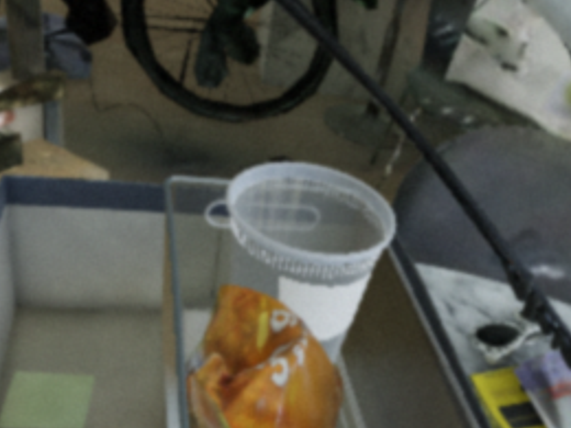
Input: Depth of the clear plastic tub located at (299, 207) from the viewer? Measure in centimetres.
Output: around 51.8 cm
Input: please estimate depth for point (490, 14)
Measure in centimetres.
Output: around 178.6 cm
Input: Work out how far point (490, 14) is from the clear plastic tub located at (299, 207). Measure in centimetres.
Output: around 147.2 cm
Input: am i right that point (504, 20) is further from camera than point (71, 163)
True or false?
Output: true
